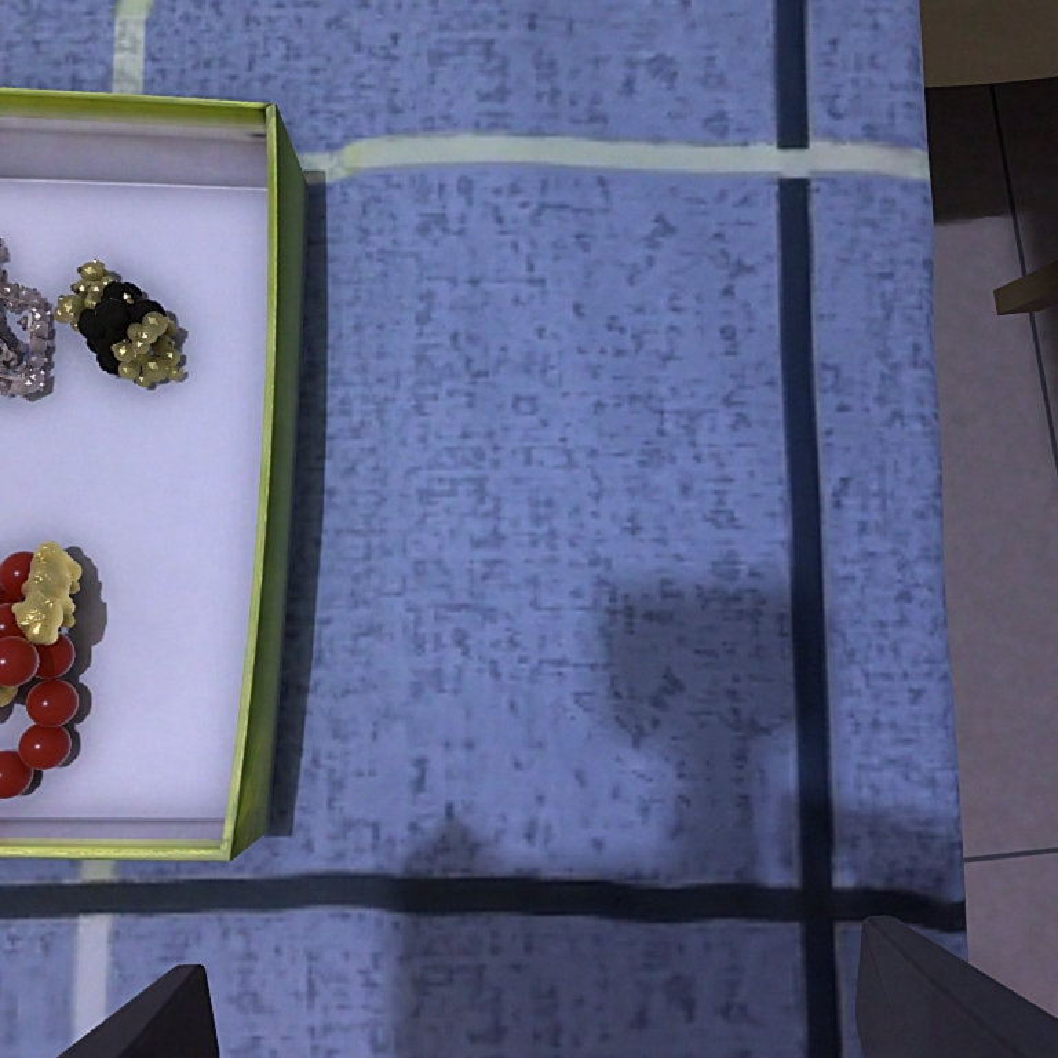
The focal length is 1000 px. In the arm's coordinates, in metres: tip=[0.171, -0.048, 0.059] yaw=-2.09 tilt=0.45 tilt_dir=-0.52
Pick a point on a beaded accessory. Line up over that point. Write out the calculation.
Beaded accessory: pixel (113, 318)
Where the gripper would land: (529, 817)
Gap right in the image: about -0.088 m
Gap up in the image: about 0.113 m
Image right, in the arm's axes = (cos(yaw), sin(yaw)) = (cos(-2.09), sin(-2.09)) = (-0.496, -0.868)
Image up, in the arm's axes = (-sin(yaw), cos(yaw)) = (0.868, -0.496)
Move = gap right * image right + gap up * image up = -0.088 * (-0.496, -0.868) + 0.113 * (0.868, -0.496) = (0.142, 0.020) m
Goal = tip + move = (0.171, -0.048) + (0.142, 0.020) = (0.313, -0.028) m
Length of the move = sqrt(0.142^2 + 0.020^2) = 0.143 m
Lined up before the move (within 0.02 m)? 0.143 >= 0.02, so no
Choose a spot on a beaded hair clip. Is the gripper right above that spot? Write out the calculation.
Beaded hair clip: pixel (40, 324)
Where the gripper would land: (529, 817)
Gap right in the image: about -0.108 m
Gap up in the image: about 0.116 m
Image right, in the arm's axes = (cos(yaw), sin(yaw)) = (cos(-2.09), sin(-2.09)) = (-0.496, -0.868)
Image up, in the arm's axes = (-sin(yaw), cos(yaw)) = (0.868, -0.496)
Move = gap right * image right + gap up * image up = -0.108 * (-0.496, -0.868) + 0.116 * (0.868, -0.496) = (0.154, 0.036) m
Goal = tip + move = (0.171, -0.048) + (0.154, 0.036) = (0.325, -0.012) m
Length of the move = sqrt(0.154^2 + 0.036^2) = 0.158 m
Lined up (within 0.02 m)? 0.158 >= 0.02, so no
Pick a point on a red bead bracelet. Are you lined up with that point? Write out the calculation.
Red bead bracelet: pixel (22, 648)
Where the gripper would land: (529, 817)
Gap right in the image: about -0.103 m
Gap up in the image: about 0.040 m
Image right, in the arm's axes = (cos(yaw), sin(yaw)) = (cos(-2.09), sin(-2.09)) = (-0.496, -0.868)
Image up, in the arm's axes = (-sin(yaw), cos(yaw)) = (0.868, -0.496)
Move = gap right * image right + gap up * image up = -0.103 * (-0.496, -0.868) + 0.040 * (0.868, -0.496) = (0.086, 0.070) m
Goal = tip + move = (0.171, -0.048) + (0.086, 0.070) = (0.257, 0.022) m
Length of the move = sqrt(0.086^2 + 0.070^2) = 0.111 m
Lined up (within 0.02 m)? 0.111 >= 0.02, so no
